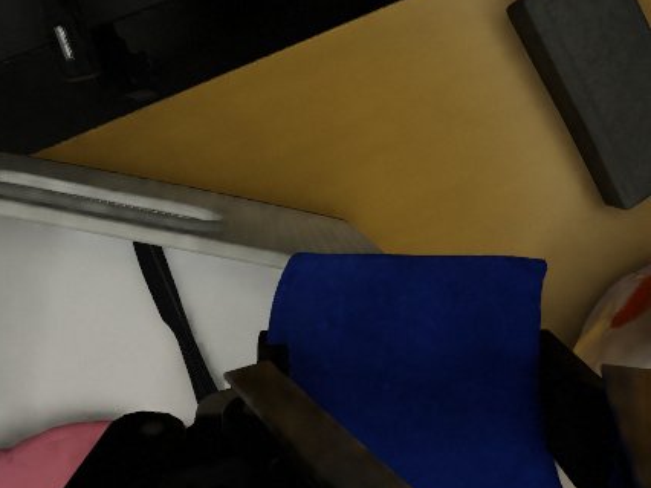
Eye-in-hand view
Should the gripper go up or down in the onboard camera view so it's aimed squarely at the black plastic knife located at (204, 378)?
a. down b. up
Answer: a
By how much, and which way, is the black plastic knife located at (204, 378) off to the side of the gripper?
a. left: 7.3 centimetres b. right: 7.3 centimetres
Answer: a
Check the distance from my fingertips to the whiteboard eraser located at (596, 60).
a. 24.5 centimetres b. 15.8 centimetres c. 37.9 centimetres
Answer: a
